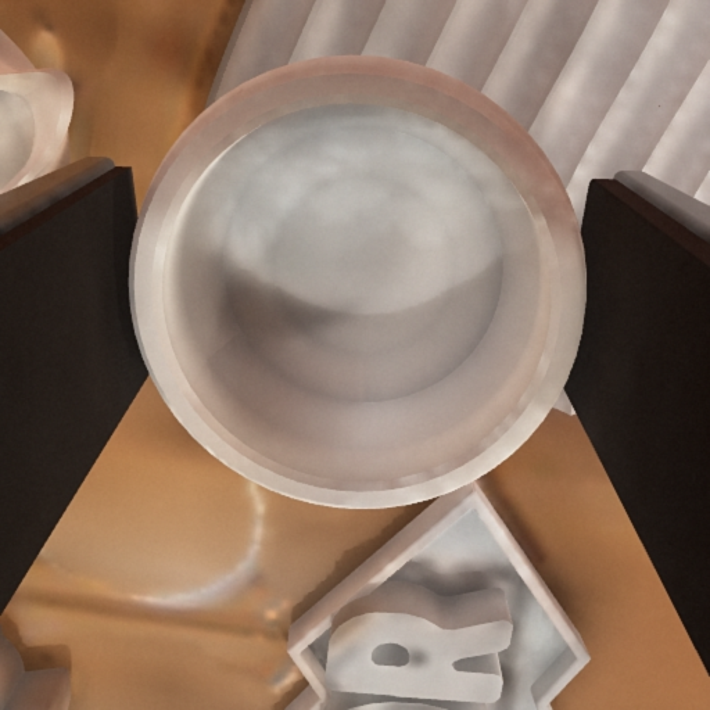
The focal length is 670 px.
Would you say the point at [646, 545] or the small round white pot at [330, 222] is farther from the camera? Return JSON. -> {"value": "small round white pot at [330, 222]"}
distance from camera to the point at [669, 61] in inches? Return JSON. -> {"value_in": 5}
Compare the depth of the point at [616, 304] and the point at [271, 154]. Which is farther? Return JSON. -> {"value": "point at [271, 154]"}
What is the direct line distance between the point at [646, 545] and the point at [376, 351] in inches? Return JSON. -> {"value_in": 2}
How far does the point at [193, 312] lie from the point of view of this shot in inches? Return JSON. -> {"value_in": 4}
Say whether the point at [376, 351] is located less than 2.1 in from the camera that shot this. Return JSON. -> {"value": false}
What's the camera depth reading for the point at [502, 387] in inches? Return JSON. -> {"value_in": 4}
